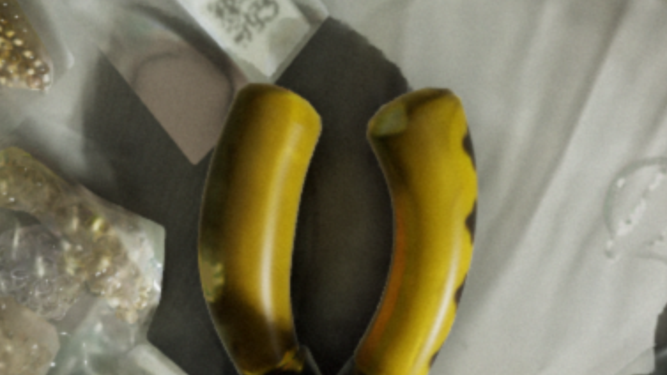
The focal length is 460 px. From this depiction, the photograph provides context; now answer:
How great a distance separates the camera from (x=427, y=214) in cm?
9.1

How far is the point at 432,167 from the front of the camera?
8.9cm

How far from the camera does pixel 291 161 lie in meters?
0.09

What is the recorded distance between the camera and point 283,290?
9.6 cm

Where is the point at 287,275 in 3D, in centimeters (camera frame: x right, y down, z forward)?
(-1.0, 1.9, 9.7)

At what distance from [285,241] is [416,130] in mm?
34

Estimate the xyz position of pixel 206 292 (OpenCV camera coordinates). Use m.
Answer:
(-0.026, 0.022, 0.095)

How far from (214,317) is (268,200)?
27 mm

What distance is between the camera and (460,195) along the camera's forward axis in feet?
0.30

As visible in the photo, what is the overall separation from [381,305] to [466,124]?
42 millimetres

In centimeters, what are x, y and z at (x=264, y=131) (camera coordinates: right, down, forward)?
(-1.3, -1.0, 8.9)

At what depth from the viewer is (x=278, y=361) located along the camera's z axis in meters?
0.10

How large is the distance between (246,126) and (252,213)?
16mm

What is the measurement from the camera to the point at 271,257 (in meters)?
0.09

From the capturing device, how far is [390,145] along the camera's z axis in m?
0.09

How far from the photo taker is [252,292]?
0.09 m
